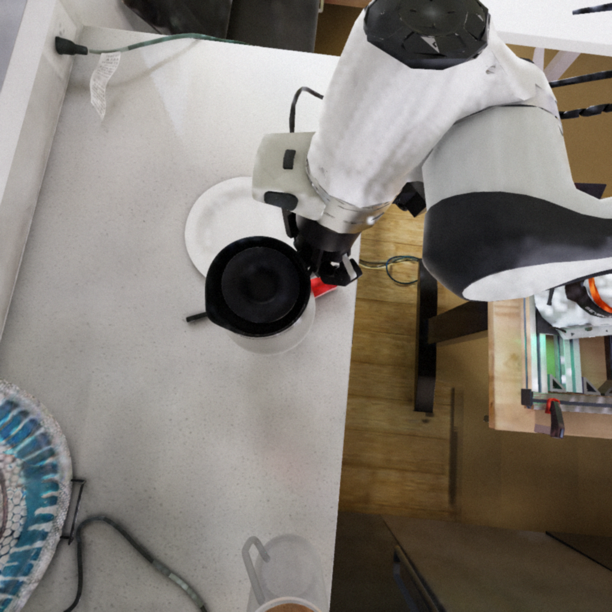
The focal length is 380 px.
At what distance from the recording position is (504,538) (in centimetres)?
128.1

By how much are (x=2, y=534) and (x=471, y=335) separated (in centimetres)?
112.1

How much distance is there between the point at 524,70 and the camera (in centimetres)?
25.1

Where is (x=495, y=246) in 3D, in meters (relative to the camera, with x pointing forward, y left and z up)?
(0.230, -0.114, 0.036)

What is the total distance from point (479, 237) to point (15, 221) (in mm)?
779

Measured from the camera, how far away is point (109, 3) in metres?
0.958

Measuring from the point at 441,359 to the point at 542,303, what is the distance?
0.784 m

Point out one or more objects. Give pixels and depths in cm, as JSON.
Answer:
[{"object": "black power cord", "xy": [80, 563], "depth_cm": 60.1}]

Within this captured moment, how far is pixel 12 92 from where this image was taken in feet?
0.700

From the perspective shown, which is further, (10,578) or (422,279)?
(422,279)

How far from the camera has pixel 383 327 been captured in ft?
5.390

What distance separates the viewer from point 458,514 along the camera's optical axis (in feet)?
4.971

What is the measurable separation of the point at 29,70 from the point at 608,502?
2130 millimetres

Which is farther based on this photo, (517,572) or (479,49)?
(517,572)

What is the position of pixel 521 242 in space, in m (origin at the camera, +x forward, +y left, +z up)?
(0.224, -0.126, 0.037)

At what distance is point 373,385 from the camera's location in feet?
5.234

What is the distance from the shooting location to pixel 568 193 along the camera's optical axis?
0.757 feet
